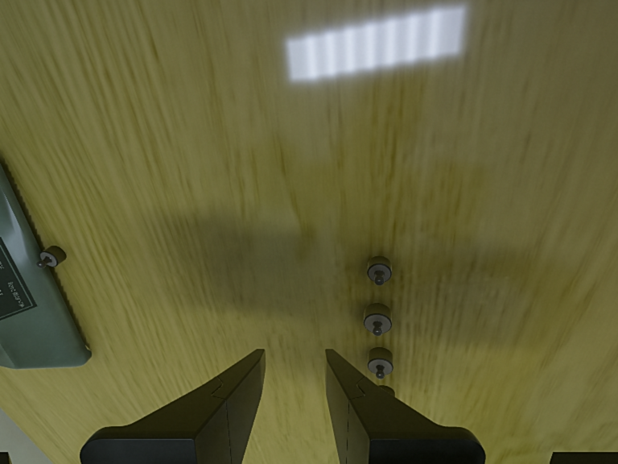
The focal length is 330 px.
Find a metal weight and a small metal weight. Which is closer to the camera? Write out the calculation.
Metal weight: at (372, 322), depth ≈ 17.1 cm
Small metal weight: at (54, 251), depth ≈ 19.6 cm
Comparison: 17.1 < 19.6
Closer: metal weight
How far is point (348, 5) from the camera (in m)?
0.110
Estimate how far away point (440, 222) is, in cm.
14.4
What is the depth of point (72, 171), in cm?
16.9
